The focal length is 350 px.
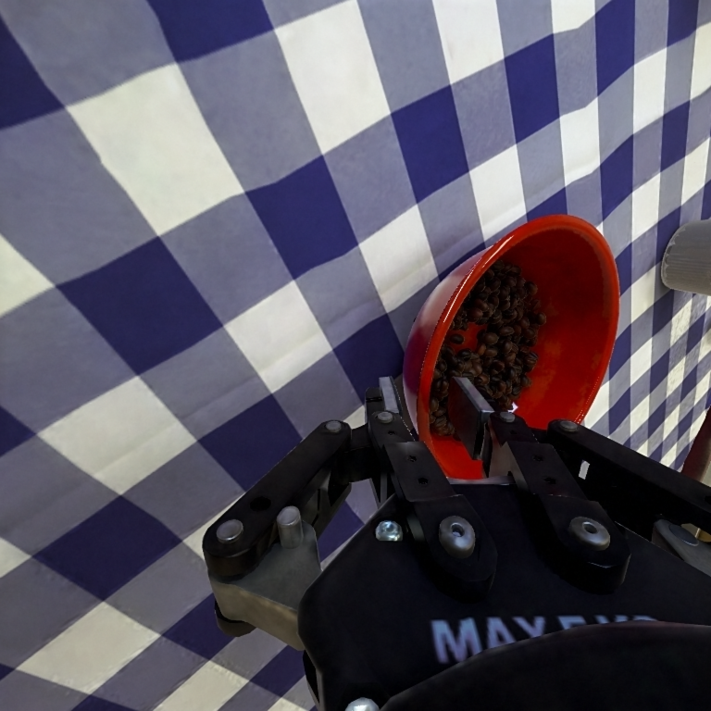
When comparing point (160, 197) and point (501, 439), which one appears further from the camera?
point (160, 197)

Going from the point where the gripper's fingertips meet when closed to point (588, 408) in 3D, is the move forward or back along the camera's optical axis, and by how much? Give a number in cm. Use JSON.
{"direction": "forward", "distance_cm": 6.9}

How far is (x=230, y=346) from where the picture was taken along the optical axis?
0.538 feet

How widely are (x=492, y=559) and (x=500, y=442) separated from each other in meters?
0.050

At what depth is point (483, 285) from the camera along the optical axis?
0.202 m

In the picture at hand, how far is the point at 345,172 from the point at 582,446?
5.88 inches

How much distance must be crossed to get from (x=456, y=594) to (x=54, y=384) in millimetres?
157

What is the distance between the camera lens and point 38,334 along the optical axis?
0.423 feet

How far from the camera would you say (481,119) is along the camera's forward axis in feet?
0.637

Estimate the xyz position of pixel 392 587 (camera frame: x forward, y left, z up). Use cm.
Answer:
(6.6, -0.7, -4.4)

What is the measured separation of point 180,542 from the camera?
0.595ft

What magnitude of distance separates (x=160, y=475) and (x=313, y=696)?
134 millimetres

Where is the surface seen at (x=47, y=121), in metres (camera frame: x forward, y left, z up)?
(0.114, 0.101, 0.076)

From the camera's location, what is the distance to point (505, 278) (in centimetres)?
21.7

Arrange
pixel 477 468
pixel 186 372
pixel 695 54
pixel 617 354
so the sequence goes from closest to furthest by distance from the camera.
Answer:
pixel 186 372, pixel 477 468, pixel 695 54, pixel 617 354

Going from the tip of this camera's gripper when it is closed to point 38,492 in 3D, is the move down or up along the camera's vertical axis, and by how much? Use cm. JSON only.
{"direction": "down", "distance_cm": 3.8}

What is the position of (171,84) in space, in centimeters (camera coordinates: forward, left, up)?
(12.6, 6.7, 9.8)

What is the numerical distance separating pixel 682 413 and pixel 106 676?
69.7cm

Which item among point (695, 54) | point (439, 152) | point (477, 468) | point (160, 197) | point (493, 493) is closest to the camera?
point (493, 493)

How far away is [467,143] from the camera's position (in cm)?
19.4

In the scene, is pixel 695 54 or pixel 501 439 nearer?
pixel 501 439

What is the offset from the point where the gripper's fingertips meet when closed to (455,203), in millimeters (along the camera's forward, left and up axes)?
(33, -26, 107)

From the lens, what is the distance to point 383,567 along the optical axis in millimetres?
70

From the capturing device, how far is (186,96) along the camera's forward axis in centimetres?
12.9

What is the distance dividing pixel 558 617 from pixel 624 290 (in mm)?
357

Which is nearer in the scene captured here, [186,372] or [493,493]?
[493,493]

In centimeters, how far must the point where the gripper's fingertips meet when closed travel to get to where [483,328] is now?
9.5
